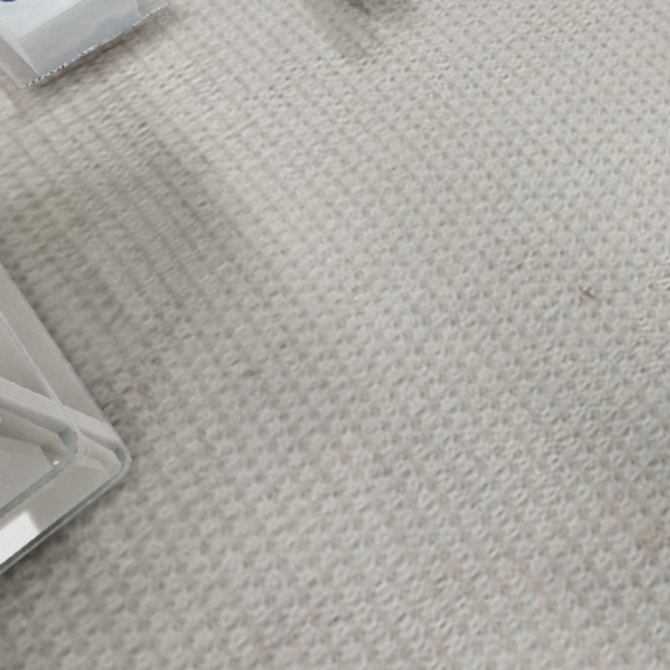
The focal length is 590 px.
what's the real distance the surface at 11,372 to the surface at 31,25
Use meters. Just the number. 0.198
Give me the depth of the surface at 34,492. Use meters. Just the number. 0.190
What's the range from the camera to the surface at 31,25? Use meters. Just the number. 0.281
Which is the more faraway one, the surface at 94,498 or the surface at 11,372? surface at 94,498
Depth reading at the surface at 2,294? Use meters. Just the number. 0.269
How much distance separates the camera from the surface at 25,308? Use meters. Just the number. 0.268
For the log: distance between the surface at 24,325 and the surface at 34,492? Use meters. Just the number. 0.105
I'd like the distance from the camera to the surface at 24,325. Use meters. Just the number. 0.266
